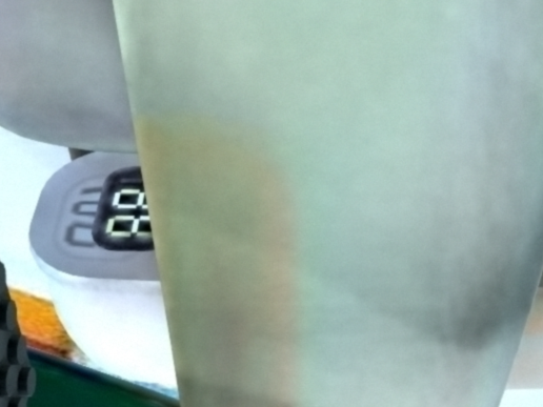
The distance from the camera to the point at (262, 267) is 2.7 inches.
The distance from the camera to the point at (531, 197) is 2.8 inches.
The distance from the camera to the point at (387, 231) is 2.6 inches.
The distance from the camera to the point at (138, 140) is 2.4 inches.
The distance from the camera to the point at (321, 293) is 2.8 inches.
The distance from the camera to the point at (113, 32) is 3.7 inches.
